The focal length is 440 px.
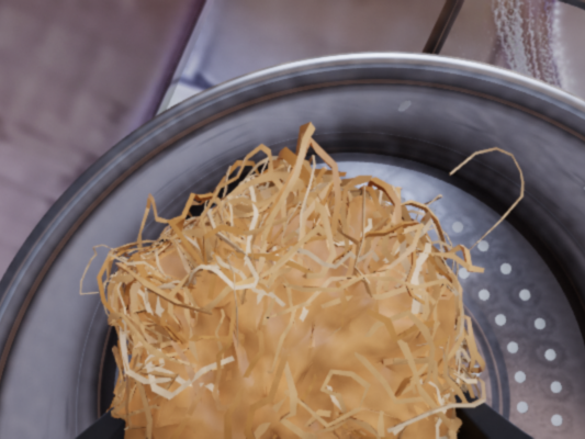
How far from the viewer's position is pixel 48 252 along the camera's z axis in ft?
0.527

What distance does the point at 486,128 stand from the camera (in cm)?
18.9

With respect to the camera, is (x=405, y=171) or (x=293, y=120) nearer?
(x=293, y=120)

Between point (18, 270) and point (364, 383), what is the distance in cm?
13.1

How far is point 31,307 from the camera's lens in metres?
0.162

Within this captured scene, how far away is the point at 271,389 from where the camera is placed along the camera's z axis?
78mm

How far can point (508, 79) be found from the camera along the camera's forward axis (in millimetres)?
157

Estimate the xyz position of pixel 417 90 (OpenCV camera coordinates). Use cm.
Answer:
(4.8, -4.9, 16.9)

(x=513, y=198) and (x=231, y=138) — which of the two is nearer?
(x=231, y=138)

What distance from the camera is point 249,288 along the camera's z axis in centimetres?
8.0

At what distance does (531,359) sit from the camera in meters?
0.238

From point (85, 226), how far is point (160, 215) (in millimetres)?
68

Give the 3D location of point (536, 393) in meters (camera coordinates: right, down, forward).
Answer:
(0.130, 0.093, 0.237)

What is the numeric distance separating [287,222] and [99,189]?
0.341 ft

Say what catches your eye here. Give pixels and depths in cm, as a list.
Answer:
- golden-brown stringy block (290, 289): 8.3 cm

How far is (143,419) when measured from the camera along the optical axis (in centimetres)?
8.4

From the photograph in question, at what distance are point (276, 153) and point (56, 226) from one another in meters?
0.121

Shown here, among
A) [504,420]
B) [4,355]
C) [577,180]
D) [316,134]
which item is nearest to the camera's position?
[504,420]
